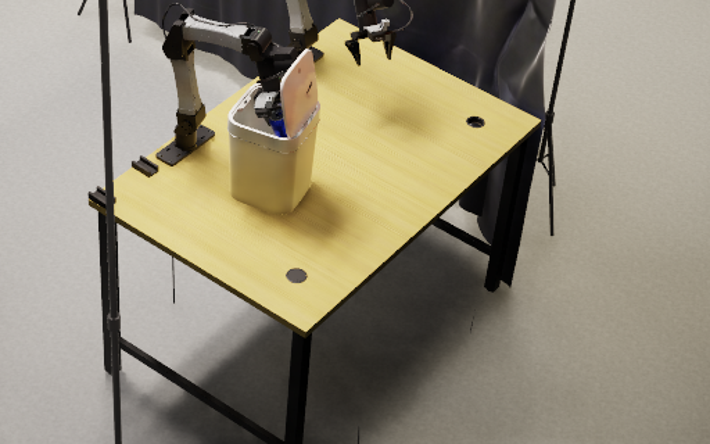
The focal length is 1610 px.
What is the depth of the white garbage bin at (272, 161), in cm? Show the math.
Physical size ≈ 25.9 cm
Opposite edges: (227, 131), (317, 131)
Size in the image = 317 - 227 = 90 px
Distance = focal length × physical size / size in the image = 1610 × 25.9 / 90 = 463.3 cm
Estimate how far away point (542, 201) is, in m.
5.87
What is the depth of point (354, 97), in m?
5.04
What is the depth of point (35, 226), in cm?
556.9
